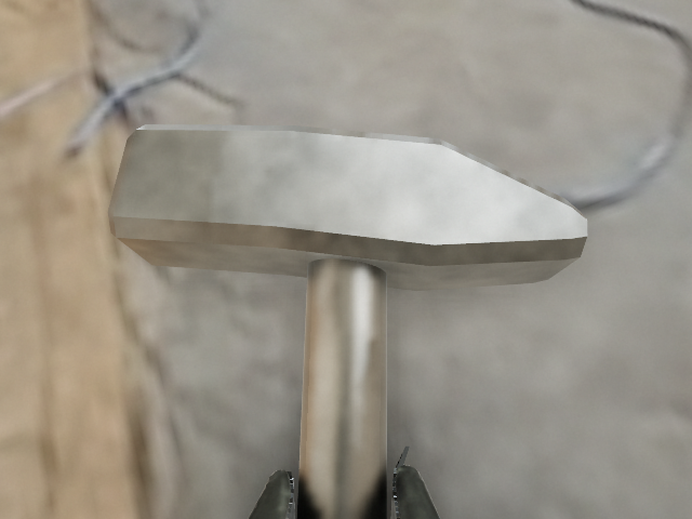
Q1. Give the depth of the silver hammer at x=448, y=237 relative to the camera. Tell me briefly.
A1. 0.091 m.

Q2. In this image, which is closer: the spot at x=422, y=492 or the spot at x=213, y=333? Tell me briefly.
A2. I'd say the spot at x=422, y=492.

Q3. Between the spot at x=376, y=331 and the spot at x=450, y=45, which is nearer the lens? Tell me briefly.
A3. Pretty sure it's the spot at x=376, y=331.

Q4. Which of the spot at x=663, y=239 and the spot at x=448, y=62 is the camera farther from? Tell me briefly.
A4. It's the spot at x=448, y=62.

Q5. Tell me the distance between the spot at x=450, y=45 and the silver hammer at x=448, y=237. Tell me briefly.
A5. Approximately 0.105 m.

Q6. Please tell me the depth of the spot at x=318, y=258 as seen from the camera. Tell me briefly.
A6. Maybe 0.097 m.

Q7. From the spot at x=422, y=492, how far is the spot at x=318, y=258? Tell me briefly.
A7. Roughly 0.044 m in a straight line.

